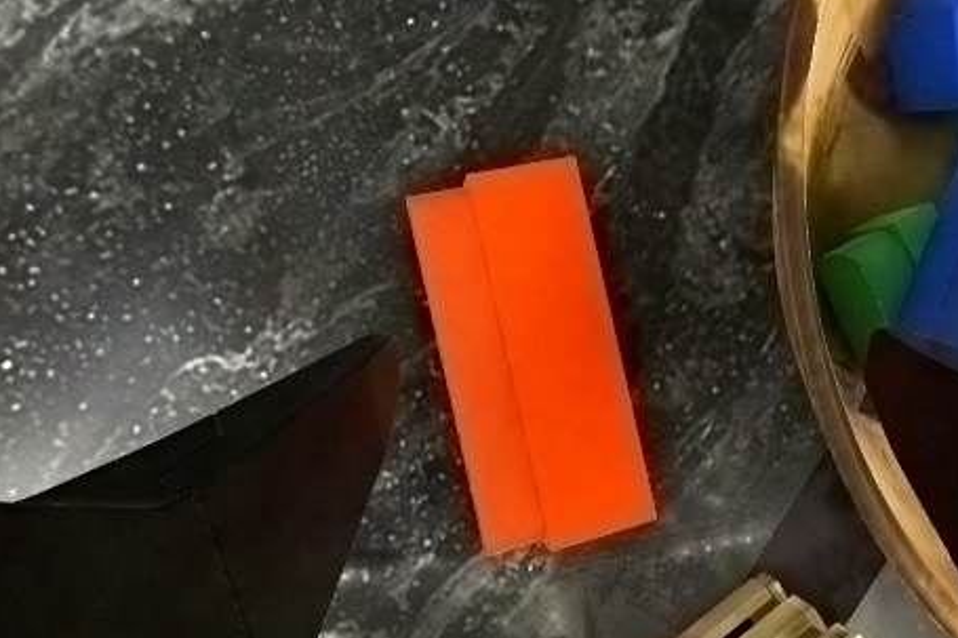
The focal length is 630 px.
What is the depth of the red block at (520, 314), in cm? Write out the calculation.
True size ≈ 12.7 cm
Edge pixels: (488, 170), (573, 545)
Size in pixels = √((573 − 488)² + (545 − 170)²) = 385 px
Distance = focal length × true size / size in pixels = 630 × 12.7 / 385 = 20.8 cm
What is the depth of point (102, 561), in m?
0.049
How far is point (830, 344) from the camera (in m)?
0.251
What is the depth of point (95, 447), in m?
0.210
